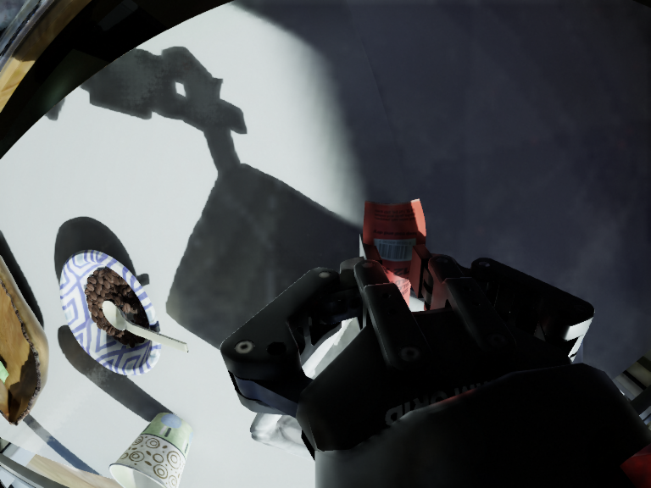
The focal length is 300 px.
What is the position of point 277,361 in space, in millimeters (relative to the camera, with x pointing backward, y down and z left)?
(-76, 32, 13)

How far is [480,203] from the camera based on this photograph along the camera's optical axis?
259 millimetres

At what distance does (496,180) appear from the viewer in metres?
0.25

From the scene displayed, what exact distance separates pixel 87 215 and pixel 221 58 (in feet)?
0.74

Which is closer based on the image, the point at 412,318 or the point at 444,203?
the point at 412,318

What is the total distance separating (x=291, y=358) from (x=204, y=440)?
1.287ft

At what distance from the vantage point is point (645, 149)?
235 mm

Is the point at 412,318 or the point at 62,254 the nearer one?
the point at 412,318

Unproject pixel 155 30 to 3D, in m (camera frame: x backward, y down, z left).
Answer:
(-0.460, -0.467, 0.371)

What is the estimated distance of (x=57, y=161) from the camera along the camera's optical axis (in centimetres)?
24.8

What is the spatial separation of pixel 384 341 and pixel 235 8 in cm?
30.7

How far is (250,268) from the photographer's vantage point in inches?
10.85

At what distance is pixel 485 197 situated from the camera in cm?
25.8

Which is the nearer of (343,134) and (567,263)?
(343,134)

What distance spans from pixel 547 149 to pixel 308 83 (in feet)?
0.83

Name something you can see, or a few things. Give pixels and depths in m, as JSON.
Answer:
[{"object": "white patterned paper cup", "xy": [159, 465], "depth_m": 0.237}, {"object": "white spoon", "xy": [118, 315], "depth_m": 0.285}, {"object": "patterned paper bowl", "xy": [142, 356], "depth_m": 0.272}]

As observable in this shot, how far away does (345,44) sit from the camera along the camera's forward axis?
0.23m

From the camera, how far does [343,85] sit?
0.777 ft
